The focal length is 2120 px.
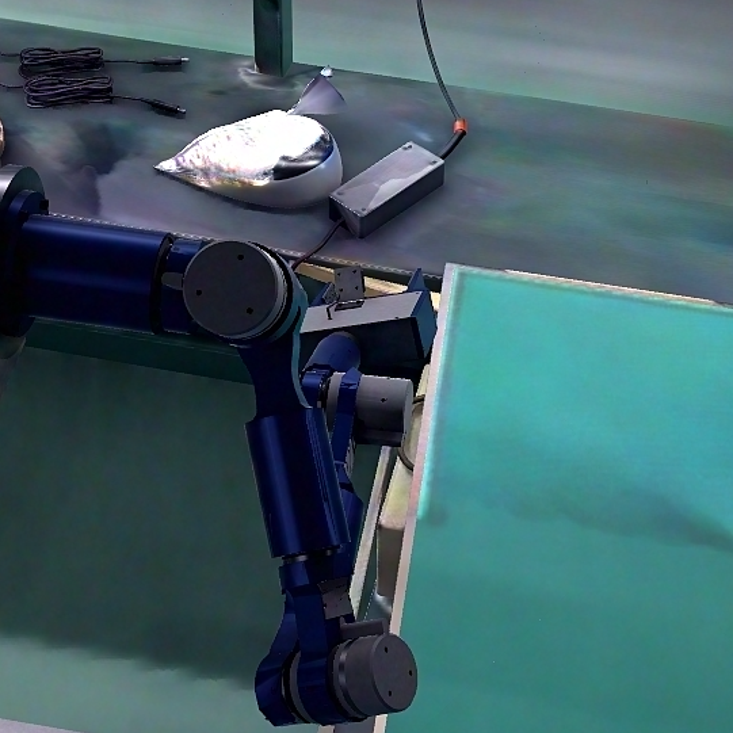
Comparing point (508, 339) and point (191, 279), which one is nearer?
point (191, 279)

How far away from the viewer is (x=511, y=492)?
2.233 m

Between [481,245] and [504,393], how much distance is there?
0.300 meters

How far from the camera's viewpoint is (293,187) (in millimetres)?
2590

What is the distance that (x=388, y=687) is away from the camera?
1664 millimetres

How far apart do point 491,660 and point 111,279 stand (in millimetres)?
647

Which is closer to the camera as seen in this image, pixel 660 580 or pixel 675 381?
pixel 660 580

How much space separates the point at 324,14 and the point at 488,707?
1227 mm

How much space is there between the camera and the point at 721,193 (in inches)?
104.31

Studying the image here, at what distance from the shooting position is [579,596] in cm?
213.5

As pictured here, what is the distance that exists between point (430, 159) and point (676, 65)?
1.425ft

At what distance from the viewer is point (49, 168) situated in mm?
2674

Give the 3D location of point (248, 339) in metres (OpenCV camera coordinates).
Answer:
(-0.092, -0.021, 1.650)

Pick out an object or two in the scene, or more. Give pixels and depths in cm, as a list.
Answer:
- dark green post (268, 21): 275.1 cm
- black power supply (427, 170): 261.8 cm
- bundled black cable (86, 61): 280.7 cm

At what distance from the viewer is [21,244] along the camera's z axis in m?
1.655

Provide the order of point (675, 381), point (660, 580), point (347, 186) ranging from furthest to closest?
point (347, 186), point (675, 381), point (660, 580)

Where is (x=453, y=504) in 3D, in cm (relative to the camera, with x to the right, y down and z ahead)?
(9.1, 14.5, 222.0)

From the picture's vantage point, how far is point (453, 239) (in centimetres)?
258.5
